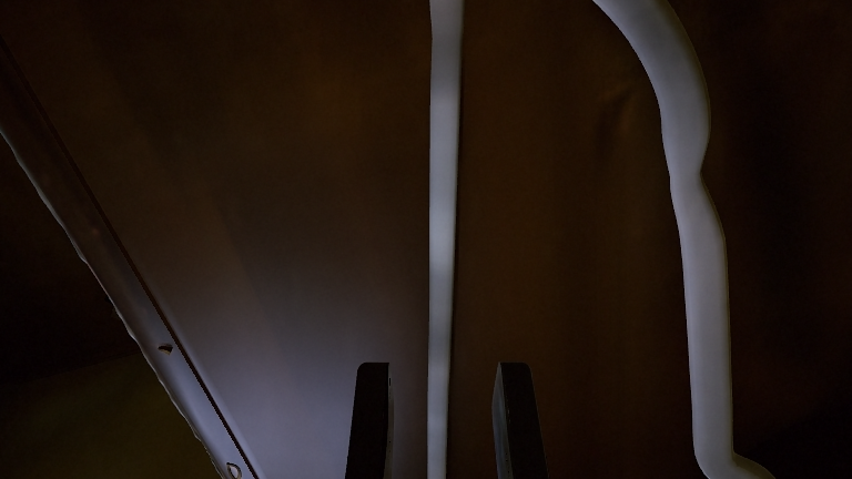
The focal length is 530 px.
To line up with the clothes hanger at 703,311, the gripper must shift right.
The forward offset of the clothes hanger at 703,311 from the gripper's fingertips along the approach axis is 2.6cm.
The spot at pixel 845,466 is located 16.4cm from the end effector's fingertips.
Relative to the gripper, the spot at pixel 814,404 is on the right.
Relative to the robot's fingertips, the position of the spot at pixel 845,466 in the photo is lower.
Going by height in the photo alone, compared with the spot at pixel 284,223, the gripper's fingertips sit lower.
